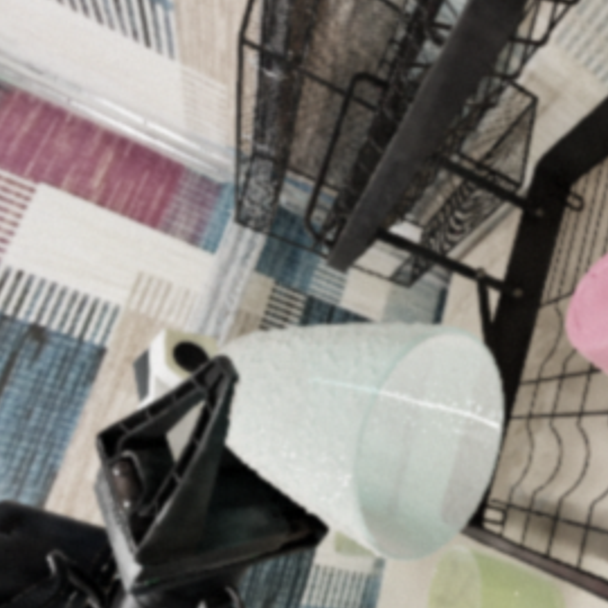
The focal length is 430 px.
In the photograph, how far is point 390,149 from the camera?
24.2cm

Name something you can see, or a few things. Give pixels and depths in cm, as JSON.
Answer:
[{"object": "translucent pale teal cup", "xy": [383, 478], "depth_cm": 17.5}, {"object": "black wire tiered shelf", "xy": [273, 201], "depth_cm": 69.1}, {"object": "green clear cup", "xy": [462, 606], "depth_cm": 29.5}]

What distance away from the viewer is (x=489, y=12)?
165mm

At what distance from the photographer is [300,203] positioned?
35.18 inches

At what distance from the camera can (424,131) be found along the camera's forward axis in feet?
0.723

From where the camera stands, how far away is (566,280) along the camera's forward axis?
17.66 inches

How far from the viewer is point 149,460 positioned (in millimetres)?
192
